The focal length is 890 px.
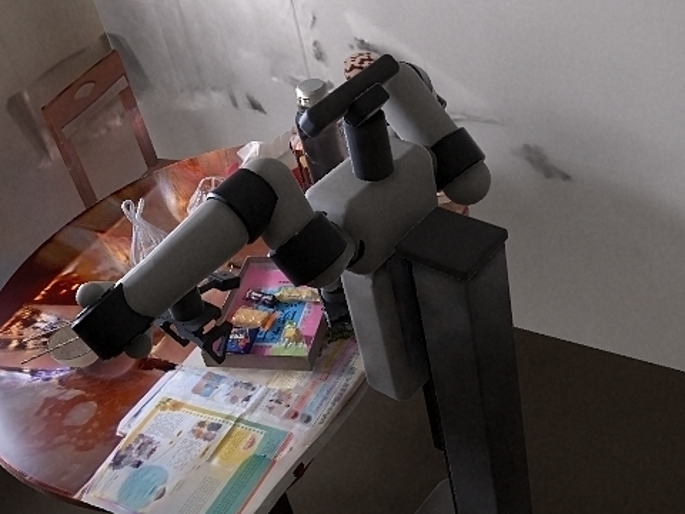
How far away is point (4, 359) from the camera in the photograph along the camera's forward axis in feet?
6.583

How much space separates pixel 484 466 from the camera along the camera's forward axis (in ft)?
4.853

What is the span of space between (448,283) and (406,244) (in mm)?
83

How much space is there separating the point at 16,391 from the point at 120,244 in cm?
48.1

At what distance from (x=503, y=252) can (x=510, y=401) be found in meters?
0.301

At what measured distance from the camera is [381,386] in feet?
4.844

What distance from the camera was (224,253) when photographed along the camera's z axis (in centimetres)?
115.8

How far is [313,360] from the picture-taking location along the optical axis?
5.897 feet

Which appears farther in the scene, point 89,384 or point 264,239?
point 89,384

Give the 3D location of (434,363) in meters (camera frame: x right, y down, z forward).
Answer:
(0.144, 0.166, 1.391)

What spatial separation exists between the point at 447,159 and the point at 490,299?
225 mm

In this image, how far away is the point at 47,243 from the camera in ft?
7.639

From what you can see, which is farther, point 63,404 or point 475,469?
point 63,404

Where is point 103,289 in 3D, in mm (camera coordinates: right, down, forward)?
(-299, 40, 1139)

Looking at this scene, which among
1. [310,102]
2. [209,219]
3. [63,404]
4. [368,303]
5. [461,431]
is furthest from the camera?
[310,102]

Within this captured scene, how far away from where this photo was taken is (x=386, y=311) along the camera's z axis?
1343mm

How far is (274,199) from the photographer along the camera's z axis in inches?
46.51
